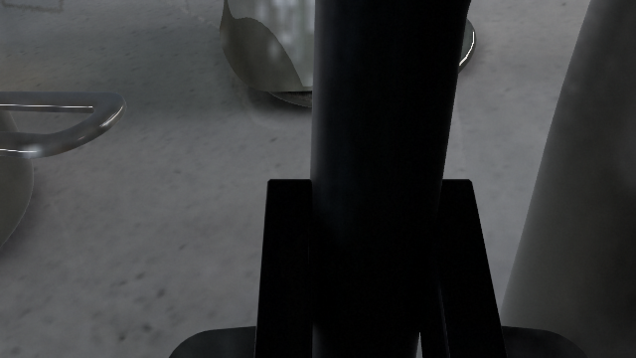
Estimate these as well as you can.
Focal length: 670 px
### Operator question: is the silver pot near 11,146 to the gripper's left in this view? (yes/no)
yes

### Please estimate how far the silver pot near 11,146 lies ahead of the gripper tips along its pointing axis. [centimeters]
about 4.3 cm

